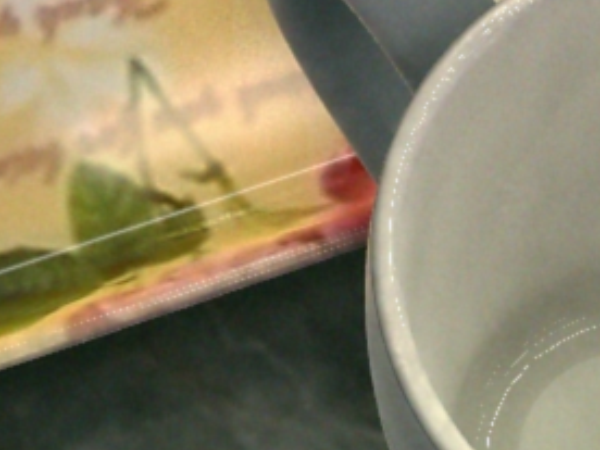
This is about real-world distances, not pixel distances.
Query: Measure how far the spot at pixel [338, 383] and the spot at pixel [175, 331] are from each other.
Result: They're about 2.0 cm apart.
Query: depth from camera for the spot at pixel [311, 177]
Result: Looks like 49.9 cm.
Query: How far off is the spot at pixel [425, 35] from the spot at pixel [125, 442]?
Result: Close to 8.0 cm.
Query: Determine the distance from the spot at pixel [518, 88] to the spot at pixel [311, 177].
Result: Best guess: 6.7 cm.
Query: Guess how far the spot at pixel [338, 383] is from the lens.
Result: 49.6 cm.
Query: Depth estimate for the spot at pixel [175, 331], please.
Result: The depth is 49.7 cm.
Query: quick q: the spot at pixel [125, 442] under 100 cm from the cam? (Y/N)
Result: Y
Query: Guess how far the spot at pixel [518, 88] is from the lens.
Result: That's 43.6 cm.
